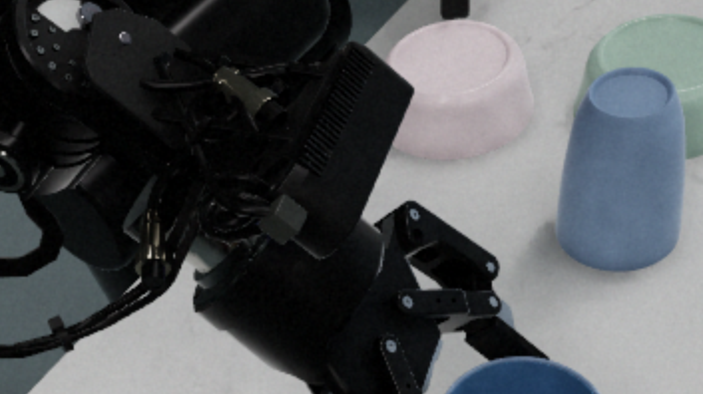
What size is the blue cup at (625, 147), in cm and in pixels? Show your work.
True size ~ 12.3 cm
Endpoints: (612, 272), (635, 67)
Size in pixels = sqrt((635 - 612)**2 + (272 - 67)**2) = 206 px
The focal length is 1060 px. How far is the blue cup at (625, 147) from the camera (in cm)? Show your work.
Distance from the camera = focal length * true size / size in pixels = 1060 * 12.3 / 206 = 63.3 cm
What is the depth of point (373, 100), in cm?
38.2
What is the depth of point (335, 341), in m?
0.44
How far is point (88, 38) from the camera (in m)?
0.38
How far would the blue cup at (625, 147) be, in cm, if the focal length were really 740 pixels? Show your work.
Distance from the camera = focal length * true size / size in pixels = 740 * 12.3 / 206 = 44.2 cm
